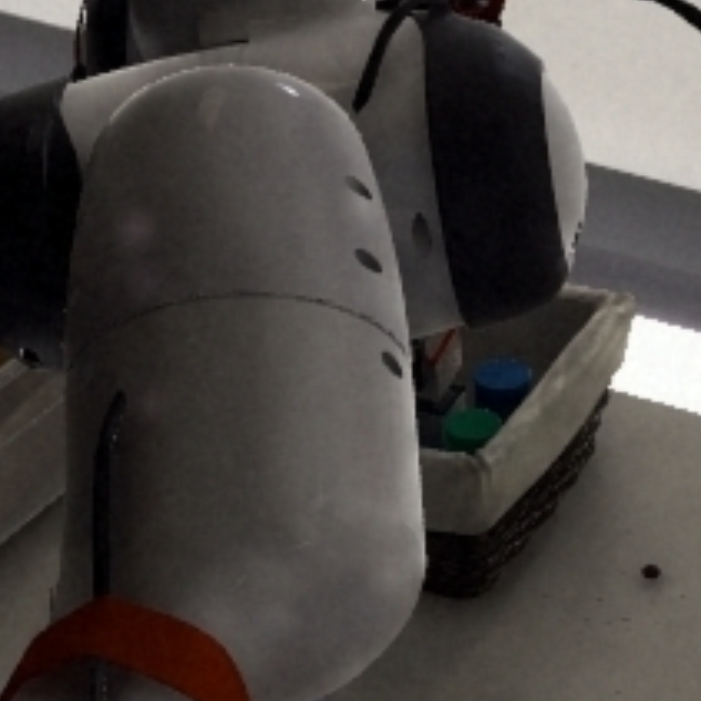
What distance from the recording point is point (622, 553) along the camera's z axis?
204.6 centimetres

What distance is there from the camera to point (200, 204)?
127.0 cm

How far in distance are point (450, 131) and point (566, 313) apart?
727 mm

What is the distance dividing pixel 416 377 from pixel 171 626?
0.88m

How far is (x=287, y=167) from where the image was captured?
50.49 inches

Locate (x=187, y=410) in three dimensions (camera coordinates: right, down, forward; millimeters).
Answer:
(-49, 18, 1231)

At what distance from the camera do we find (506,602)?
201.3cm

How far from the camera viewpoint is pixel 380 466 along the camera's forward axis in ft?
4.07

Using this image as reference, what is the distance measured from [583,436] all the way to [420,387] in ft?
0.28

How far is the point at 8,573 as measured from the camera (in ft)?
6.72

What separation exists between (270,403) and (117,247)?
0.268 feet

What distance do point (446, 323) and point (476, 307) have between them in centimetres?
1.9

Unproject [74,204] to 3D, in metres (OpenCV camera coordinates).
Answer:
(-0.092, -0.049, 1.372)

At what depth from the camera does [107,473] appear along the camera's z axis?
1.22 m

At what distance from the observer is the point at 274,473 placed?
1.22 meters

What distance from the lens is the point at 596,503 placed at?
208.4cm

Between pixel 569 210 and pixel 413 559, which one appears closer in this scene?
pixel 413 559

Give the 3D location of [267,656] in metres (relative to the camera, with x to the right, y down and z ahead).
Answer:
(-0.025, 0.091, 1.222)

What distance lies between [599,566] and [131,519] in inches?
33.07
